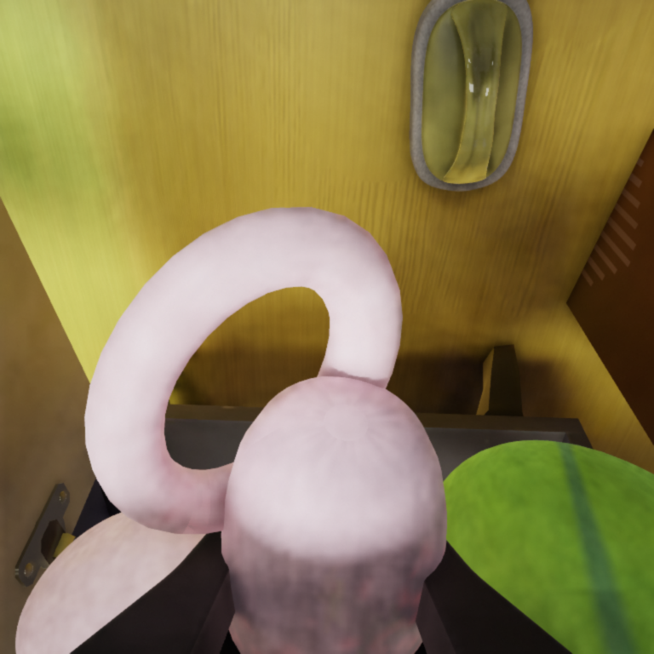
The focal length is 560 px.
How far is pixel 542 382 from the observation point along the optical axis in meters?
0.575

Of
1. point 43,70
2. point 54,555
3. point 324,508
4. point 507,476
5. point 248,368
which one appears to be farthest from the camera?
point 248,368

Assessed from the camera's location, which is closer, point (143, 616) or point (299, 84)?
point (143, 616)

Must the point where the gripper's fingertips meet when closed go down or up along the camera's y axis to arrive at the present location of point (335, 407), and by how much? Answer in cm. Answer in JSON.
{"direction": "up", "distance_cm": 2.8}

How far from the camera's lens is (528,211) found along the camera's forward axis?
0.464 meters

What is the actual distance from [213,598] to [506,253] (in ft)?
1.515

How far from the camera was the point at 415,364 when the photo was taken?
0.563 m

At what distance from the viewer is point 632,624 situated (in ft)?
0.324

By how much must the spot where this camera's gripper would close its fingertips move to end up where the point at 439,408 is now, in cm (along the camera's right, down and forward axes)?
(12.2, 5.0, 48.5)

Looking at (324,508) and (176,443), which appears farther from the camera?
(176,443)

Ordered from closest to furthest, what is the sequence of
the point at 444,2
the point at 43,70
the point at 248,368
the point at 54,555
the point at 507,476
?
the point at 507,476 < the point at 54,555 < the point at 444,2 < the point at 43,70 < the point at 248,368

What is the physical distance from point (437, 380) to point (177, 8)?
398mm

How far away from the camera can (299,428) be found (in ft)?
0.206

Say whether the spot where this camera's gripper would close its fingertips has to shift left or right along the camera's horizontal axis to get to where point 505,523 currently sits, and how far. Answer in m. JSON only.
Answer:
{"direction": "right", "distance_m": 0.041}

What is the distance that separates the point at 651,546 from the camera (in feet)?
0.363

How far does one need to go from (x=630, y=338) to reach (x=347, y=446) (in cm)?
42.1

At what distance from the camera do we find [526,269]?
496 millimetres

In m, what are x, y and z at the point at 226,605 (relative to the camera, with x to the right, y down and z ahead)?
(-0.014, 0.038, 0.077)

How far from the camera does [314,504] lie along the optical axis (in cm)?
6.1

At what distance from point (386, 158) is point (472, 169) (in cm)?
7.2

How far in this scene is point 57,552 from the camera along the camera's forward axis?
0.333 metres

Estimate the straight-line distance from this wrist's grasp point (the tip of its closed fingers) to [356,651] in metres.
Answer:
0.037

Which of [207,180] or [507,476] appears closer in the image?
[507,476]

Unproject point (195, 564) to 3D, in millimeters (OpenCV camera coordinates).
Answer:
(-18, 33, 78)

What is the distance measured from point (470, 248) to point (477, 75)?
165 millimetres

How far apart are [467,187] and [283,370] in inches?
10.12

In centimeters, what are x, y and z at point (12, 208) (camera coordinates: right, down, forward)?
(-26.3, -9.9, 46.6)
